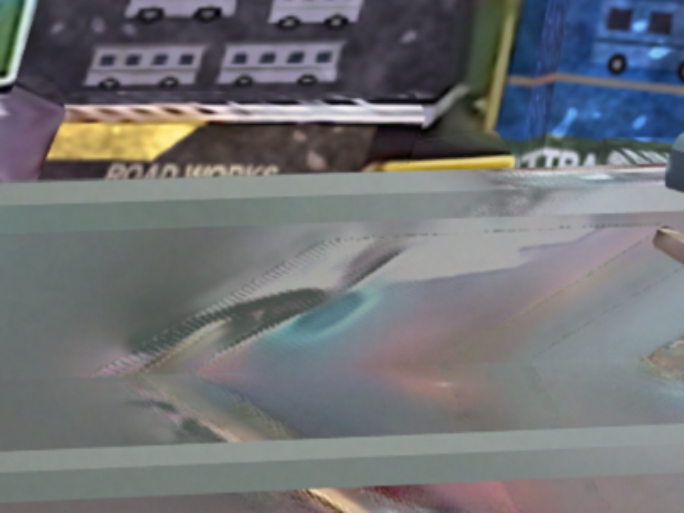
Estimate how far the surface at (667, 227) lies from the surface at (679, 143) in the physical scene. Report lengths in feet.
0.3 feet

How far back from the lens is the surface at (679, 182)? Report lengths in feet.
9.8 feet

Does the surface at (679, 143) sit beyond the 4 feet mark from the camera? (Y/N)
Y

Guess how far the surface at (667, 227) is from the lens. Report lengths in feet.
9.6 feet

